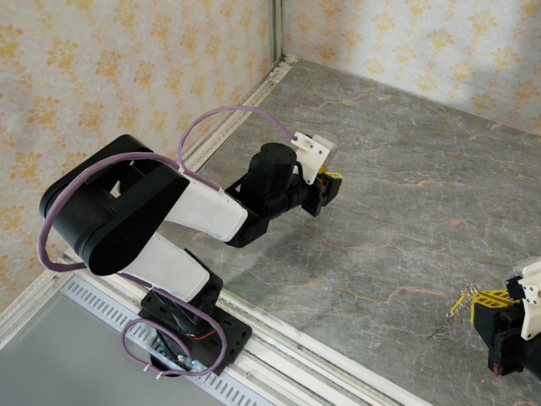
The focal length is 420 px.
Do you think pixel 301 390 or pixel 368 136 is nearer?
pixel 301 390

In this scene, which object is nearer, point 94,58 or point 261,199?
point 261,199

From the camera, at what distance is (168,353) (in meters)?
0.726

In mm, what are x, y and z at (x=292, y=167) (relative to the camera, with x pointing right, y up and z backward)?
(33, 53, -631)

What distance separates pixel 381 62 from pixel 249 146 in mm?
419

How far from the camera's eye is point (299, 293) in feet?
2.558

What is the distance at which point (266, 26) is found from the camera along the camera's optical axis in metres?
1.165

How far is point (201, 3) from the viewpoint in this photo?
893 millimetres

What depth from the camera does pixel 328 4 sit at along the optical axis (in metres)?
1.067

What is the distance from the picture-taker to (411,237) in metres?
0.846

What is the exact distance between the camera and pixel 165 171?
0.418 meters

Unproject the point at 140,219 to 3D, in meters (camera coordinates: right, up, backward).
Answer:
(-0.124, -0.016, -0.407)

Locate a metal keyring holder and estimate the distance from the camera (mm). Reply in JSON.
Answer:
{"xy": [450, 312], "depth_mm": 693}

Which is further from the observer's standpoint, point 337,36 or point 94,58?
point 337,36

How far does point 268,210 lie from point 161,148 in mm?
430

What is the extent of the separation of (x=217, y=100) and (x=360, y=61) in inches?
15.45

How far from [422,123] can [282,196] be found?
1.747ft

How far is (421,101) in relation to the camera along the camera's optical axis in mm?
1086
